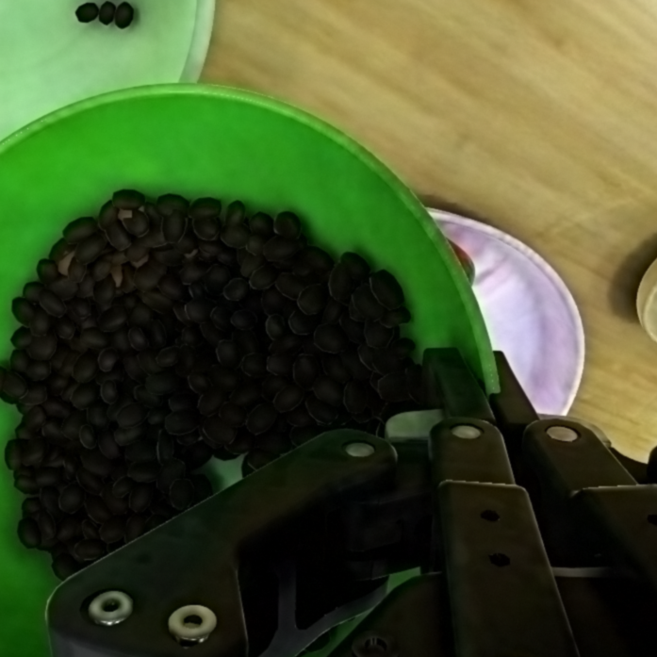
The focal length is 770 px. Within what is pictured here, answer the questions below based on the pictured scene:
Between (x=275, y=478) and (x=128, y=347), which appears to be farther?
(x=128, y=347)

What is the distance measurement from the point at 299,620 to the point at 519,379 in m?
0.329

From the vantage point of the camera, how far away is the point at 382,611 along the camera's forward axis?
0.091 metres

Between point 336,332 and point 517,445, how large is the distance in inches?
2.99

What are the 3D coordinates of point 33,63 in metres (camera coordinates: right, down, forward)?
(-0.104, -0.093, 0.268)

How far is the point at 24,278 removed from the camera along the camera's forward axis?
216mm

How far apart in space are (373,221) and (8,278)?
0.346 feet

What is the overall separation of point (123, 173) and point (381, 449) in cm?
12.0

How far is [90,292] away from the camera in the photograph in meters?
0.219

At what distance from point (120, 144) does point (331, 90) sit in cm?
12.6

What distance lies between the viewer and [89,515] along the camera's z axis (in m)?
0.218

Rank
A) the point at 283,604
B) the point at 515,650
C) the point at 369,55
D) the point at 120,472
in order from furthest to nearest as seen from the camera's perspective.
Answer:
the point at 369,55
the point at 120,472
the point at 283,604
the point at 515,650

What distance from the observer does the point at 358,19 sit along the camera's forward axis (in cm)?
28.3

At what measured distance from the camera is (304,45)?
0.286m

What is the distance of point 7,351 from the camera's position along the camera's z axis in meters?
0.221

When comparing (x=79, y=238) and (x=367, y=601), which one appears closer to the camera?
(x=367, y=601)

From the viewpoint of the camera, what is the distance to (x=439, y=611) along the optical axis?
91mm

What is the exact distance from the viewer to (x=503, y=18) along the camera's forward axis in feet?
0.963

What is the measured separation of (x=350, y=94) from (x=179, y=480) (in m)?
0.168

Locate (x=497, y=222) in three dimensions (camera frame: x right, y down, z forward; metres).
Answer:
(0.076, -0.048, 0.357)

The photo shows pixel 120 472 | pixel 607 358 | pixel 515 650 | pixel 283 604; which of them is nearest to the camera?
pixel 515 650

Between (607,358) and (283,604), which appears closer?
(283,604)

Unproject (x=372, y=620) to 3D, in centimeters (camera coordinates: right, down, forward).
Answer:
(0.5, 3.4, 8.9)
